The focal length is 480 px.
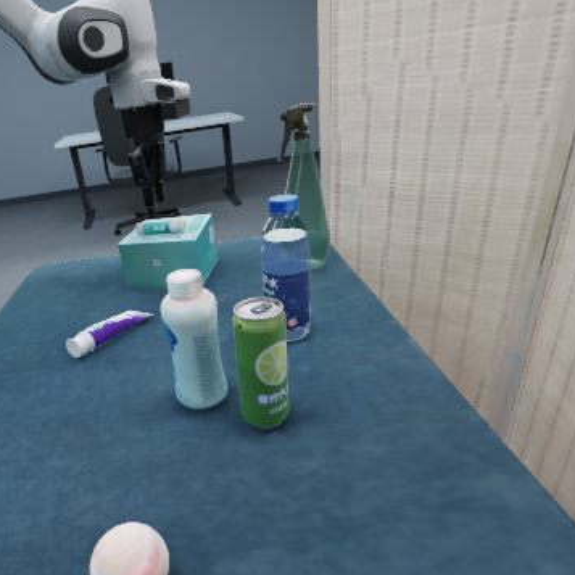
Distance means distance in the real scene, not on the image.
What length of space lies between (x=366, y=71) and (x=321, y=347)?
25.71 inches

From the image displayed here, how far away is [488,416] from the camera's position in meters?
1.204

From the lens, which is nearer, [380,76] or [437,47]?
[437,47]

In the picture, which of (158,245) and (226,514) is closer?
(226,514)

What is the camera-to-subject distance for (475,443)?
20.72 inches

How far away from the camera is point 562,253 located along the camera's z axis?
973mm

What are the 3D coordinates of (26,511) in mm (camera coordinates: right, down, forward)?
(-265, 228, 425)

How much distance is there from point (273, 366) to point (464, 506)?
0.217 m

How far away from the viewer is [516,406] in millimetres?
1126

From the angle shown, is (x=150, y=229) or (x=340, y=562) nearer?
(x=340, y=562)

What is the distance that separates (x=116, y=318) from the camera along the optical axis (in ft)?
2.524

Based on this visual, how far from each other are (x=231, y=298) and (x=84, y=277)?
37.7cm

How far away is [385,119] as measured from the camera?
1.105 meters

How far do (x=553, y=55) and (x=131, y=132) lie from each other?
70.2cm

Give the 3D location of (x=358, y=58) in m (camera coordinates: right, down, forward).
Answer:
(0.128, -0.457, 1.093)

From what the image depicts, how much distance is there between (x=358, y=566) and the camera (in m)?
0.388

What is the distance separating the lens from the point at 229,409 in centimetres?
57.9
